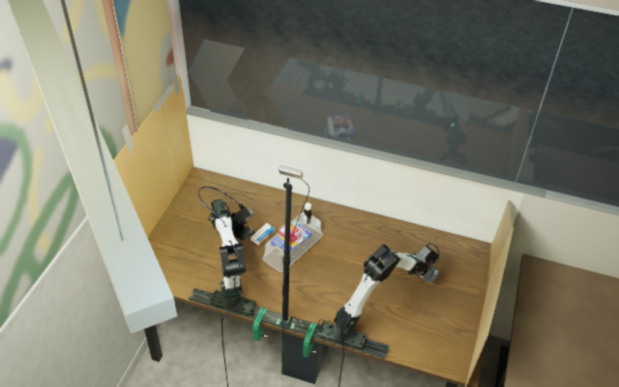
The camera is separated from the white box at pixel (261,235) by 10.9 feet.
The surface at (94,373) lies at roughly 10.5 feet from the camera.
In the comparison between the surface at (423,215) and the surface at (446,368), the closer to the camera is the surface at (446,368).
Relative to the camera, the surface at (174,73) sits at a depth of 10.4 feet.
The surface at (424,254) sits 9.7 feet from the camera.
